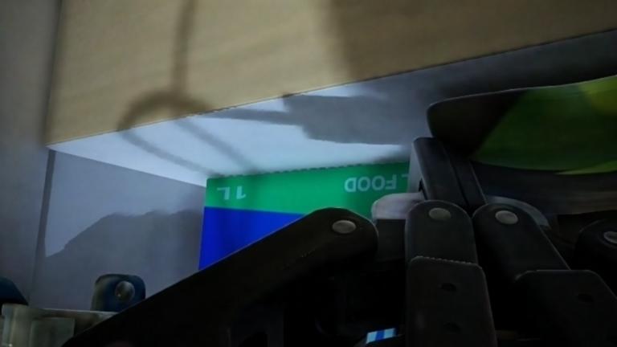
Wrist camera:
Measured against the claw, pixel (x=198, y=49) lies left.
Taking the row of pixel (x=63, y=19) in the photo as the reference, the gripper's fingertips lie below it.
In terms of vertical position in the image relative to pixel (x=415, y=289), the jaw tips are further up.
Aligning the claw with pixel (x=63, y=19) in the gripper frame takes 0.13 meters left and 0.01 meters up.
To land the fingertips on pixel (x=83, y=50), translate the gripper 0.11 meters left, 0.01 meters up and 0.08 meters forward.
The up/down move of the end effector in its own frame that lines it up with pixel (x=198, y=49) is 0.02 meters up.
